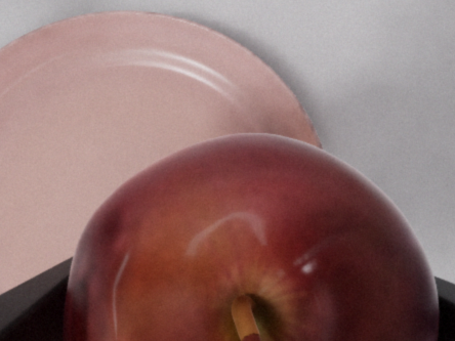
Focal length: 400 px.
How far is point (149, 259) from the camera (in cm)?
6.6
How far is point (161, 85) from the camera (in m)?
0.219
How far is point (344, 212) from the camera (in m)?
0.068
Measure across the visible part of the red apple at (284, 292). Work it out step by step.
True size ≈ 6.4 cm
Endpoints: (66, 292), (437, 292)
Size in the image = 437 - 66 = 371 px
